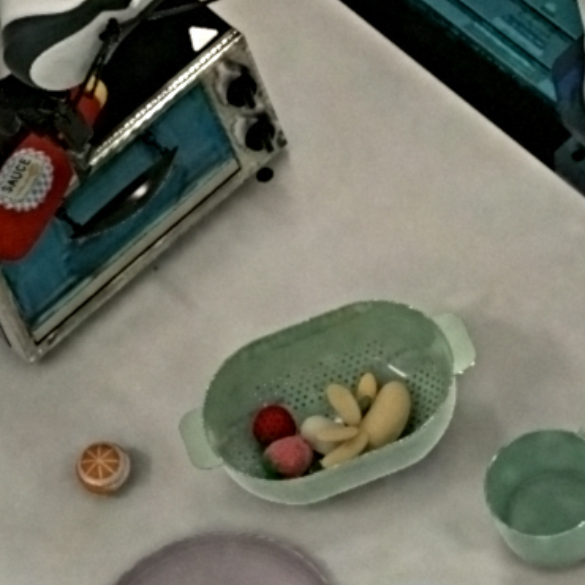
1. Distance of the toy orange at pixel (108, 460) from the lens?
Around 4.46 meters.
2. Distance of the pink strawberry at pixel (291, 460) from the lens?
Around 4.42 meters.
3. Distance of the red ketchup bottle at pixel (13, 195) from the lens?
Around 4.36 meters.
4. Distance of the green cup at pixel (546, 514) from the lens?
Around 4.37 meters.
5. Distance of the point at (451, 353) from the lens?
Around 4.38 meters.
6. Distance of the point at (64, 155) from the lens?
Around 4.40 meters.
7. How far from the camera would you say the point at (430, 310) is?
Around 4.53 meters.
